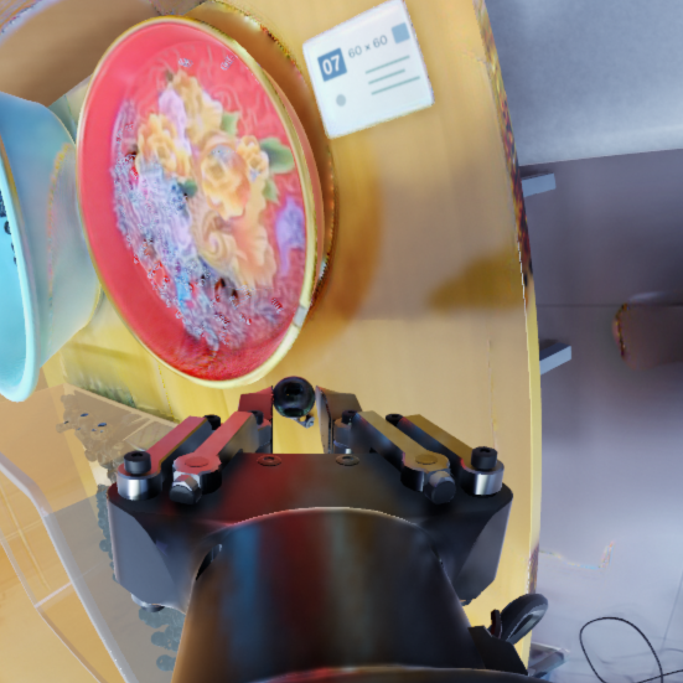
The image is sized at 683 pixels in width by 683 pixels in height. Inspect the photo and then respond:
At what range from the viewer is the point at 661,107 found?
1.119 ft

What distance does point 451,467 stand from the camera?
0.427 ft

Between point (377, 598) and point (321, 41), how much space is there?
0.237 m

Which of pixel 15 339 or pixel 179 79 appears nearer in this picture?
pixel 179 79

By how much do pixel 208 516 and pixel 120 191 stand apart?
327mm

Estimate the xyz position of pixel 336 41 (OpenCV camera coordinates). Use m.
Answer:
(0.001, -0.136, 0.225)

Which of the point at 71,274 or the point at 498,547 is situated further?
the point at 71,274

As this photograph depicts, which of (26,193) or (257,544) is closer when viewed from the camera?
(257,544)

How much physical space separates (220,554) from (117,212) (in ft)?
1.144

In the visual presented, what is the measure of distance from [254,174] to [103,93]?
0.445ft

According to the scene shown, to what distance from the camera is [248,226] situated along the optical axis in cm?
30.1

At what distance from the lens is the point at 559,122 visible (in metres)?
0.394

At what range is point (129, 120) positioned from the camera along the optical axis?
1.098ft

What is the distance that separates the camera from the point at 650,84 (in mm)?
339

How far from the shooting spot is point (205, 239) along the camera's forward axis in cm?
32.8

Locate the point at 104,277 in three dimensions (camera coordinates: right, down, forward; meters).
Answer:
(-0.173, -0.045, 0.375)

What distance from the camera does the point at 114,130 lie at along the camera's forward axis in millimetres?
343
